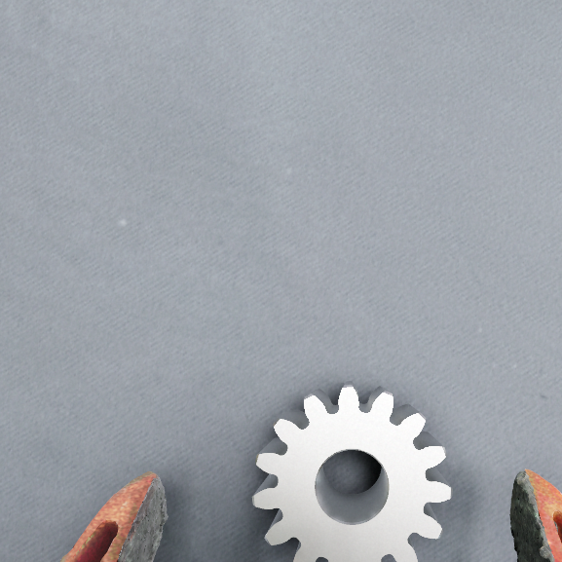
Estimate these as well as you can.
**Estimate how far from the lens the silver planetary gear at 293,466 is. I need it in m.**
0.111 meters

**How far is it from the silver planetary gear at 293,466 over to the surface at 57,289? I need it in m.**
0.082 meters

**Which is closer: the surface at 475,545, the surface at 57,289?**
the surface at 475,545

**Tell me the distance between the camera and the surface at 165,449. I need it in m.**
0.141 meters

**Please verify whether the lens is less than 0.096 meters from the surface at 4,543.**
no

**How far into the scene is the surface at 123,447, counting from the camera? I need it in m.**
0.142 meters

**In this picture, how far from the camera is the surface at 12,296? I need it in m.**
0.153 meters

